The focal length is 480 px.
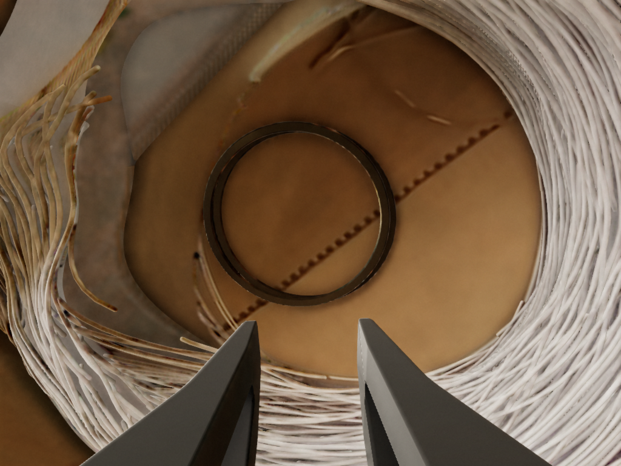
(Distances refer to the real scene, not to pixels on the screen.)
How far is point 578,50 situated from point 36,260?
22.4cm

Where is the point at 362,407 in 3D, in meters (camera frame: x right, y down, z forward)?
(0.012, 0.038, 0.107)

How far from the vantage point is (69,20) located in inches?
6.54

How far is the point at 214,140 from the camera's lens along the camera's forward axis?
23.8 cm

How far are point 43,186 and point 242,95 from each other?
0.095 meters

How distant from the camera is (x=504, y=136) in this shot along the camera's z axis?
0.219 m

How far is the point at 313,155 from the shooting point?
23.4 cm

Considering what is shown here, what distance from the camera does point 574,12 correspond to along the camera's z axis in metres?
0.151

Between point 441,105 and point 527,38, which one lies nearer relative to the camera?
point 527,38

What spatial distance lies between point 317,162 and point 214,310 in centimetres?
10.0

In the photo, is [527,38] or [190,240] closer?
[527,38]

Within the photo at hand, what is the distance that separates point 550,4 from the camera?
0.154 m

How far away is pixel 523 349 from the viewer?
8.58 inches

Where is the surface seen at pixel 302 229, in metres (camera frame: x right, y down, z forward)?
(-0.004, -0.002, 0.245)

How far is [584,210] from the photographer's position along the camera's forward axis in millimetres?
188

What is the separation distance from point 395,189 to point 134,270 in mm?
148

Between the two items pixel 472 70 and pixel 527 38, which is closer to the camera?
pixel 527 38

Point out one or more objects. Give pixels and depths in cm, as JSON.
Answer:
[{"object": "dark ring", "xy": [381, 196], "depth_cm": 23.1}]
